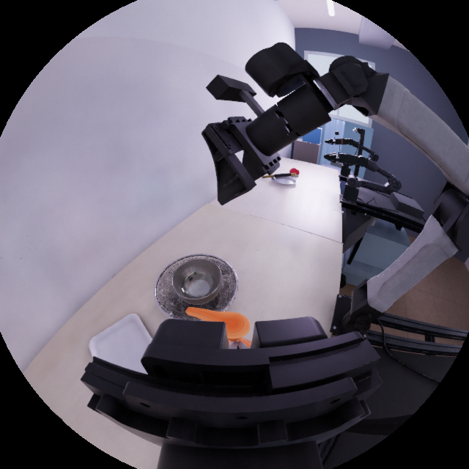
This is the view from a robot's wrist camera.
fingertips → the large silver container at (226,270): 13.6in
fingertips → the grey bowl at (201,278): 14.2in
fingertips → pixel (144,326): 15.0in
fingertips → pixel (431,250): 11.9in
fingertips → pixel (310,102): 10.2in
